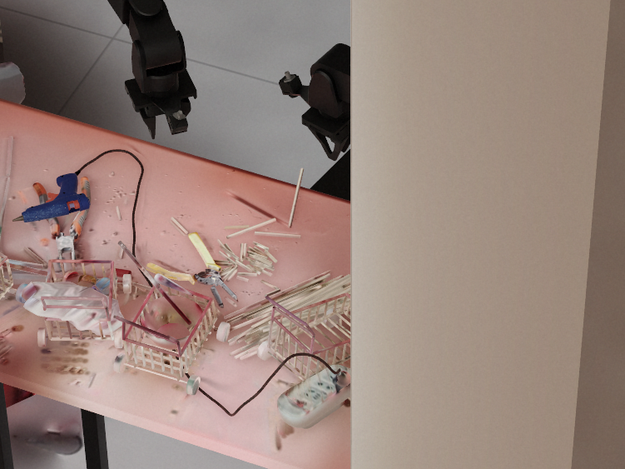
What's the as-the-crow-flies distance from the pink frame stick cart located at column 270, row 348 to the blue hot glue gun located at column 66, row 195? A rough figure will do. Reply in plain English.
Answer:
Roughly 0.5 m in a straight line.
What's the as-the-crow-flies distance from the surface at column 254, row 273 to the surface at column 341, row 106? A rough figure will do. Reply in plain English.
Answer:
Roughly 0.3 m in a straight line.
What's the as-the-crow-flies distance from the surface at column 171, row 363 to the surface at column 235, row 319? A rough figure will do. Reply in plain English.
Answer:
Roughly 0.2 m in a straight line.
